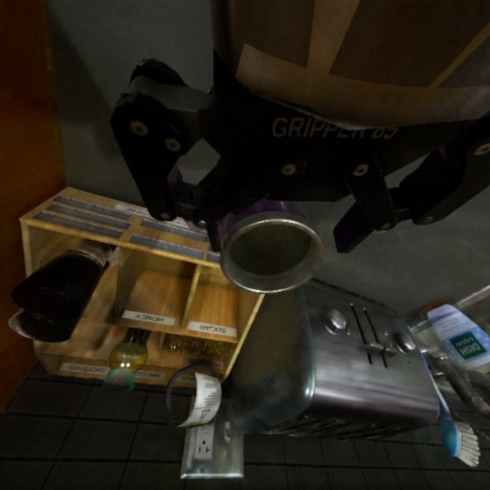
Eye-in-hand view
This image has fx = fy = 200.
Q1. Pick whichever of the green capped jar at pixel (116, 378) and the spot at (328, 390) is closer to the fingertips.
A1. the spot at (328, 390)

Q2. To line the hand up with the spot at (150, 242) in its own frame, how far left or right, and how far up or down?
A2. left 0.142 m, up 0.043 m

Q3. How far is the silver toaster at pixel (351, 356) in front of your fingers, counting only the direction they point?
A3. 0.190 m

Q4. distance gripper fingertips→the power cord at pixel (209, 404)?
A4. 0.286 m

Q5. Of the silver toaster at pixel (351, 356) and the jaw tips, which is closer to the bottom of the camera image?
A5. the silver toaster at pixel (351, 356)

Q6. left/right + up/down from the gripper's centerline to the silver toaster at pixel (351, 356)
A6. right 0.137 m, down 0.086 m

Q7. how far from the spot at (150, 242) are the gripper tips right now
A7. 0.166 m

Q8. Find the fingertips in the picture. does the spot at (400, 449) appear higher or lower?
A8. lower

